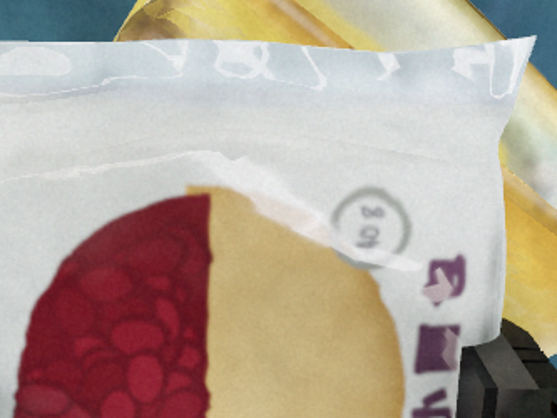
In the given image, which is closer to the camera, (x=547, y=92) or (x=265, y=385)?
(x=265, y=385)

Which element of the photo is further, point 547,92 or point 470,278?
point 547,92

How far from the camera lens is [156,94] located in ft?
0.424

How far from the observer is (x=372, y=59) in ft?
0.429

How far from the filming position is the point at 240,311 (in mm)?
123

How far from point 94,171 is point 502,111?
0.056 m

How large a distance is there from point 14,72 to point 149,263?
32 mm

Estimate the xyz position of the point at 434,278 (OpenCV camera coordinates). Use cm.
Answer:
(2.0, 0.9, 12.5)

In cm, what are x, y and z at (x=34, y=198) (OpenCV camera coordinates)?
(-3.0, -0.1, 12.1)

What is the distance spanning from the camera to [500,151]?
20.0cm

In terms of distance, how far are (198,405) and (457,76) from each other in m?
0.056

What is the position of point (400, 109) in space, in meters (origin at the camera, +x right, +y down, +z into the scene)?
(0.016, -0.013, 0.131)

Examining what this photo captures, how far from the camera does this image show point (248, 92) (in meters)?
0.130

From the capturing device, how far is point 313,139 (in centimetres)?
12.1

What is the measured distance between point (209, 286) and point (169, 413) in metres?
0.019

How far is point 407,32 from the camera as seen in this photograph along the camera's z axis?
0.631 feet

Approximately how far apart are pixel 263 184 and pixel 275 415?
0.031 metres

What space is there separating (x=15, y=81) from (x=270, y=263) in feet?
0.139

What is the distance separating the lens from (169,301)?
0.404ft

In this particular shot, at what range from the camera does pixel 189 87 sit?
12.9 centimetres
